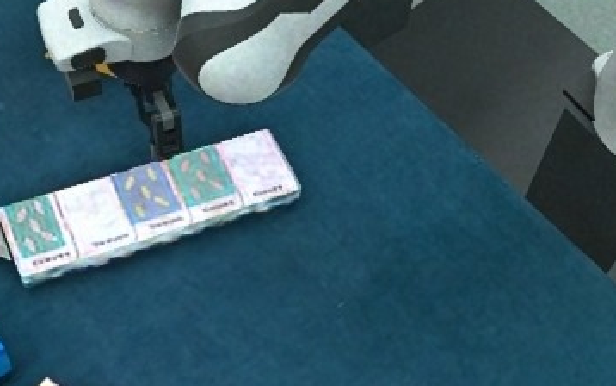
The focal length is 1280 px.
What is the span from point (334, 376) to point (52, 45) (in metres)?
0.414

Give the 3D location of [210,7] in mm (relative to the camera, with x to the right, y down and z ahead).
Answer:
(-74, -141, 966)

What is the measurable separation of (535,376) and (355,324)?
18.2cm

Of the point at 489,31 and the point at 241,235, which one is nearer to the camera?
the point at 241,235

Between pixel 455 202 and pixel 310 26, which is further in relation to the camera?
pixel 455 202

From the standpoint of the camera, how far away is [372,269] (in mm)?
1288

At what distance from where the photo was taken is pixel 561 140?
1445mm

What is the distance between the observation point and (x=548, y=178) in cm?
151.4

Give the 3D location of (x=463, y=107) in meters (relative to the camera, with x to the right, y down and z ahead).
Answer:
(0.253, -0.138, 2.066)

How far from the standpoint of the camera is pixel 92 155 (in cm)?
132.8

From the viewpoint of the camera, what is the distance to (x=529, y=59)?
83.59 inches

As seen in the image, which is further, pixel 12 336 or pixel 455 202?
pixel 455 202

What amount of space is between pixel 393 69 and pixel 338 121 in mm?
741

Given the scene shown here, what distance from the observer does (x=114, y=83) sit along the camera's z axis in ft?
4.506

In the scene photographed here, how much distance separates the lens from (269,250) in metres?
1.290

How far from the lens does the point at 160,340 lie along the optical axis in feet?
4.050

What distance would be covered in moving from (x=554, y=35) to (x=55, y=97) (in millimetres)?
1061

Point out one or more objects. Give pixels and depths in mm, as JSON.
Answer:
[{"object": "long patterned package", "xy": [229, 173], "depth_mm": 1291}]
